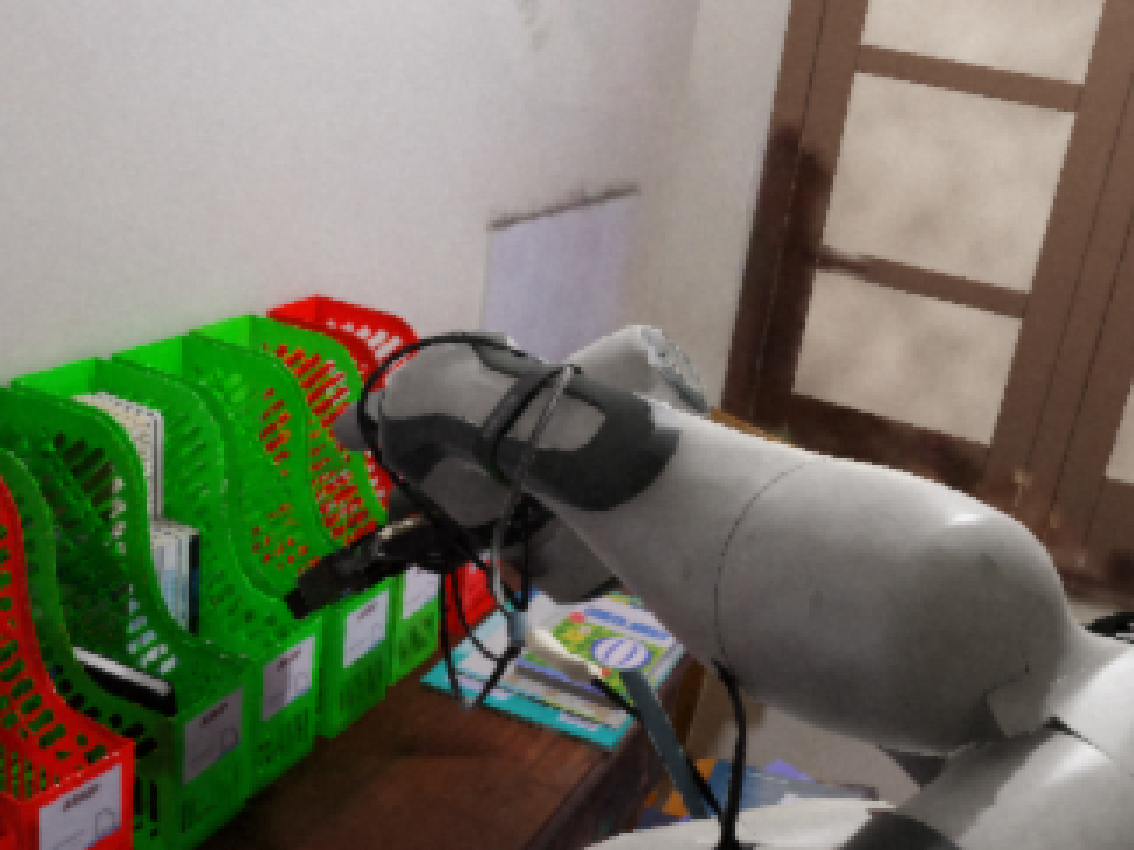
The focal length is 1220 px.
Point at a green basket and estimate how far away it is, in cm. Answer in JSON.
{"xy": [288, 694], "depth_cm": 98.7}
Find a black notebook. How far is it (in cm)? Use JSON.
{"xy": [152, 683], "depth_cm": 86.0}
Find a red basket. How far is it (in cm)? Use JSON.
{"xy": [85, 820], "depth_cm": 80.2}
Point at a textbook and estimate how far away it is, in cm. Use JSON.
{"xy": [561, 722], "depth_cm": 112.6}
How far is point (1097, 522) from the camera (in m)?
2.08
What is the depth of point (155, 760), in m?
0.87
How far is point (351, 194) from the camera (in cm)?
131.2
